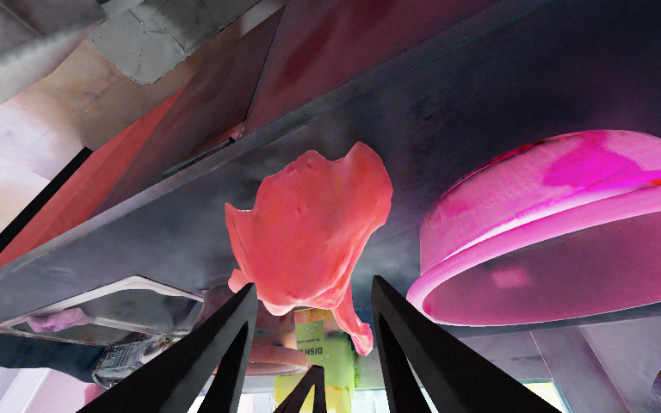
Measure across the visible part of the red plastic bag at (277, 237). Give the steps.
Actual span: about 12.2 cm
Endpoints: (228, 231), (363, 248)
Span in the image = sqrt((363 - 228)^2 + (248 - 231)^2) = 136 px
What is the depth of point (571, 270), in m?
0.371
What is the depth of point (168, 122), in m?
0.596
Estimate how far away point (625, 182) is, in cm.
17.1
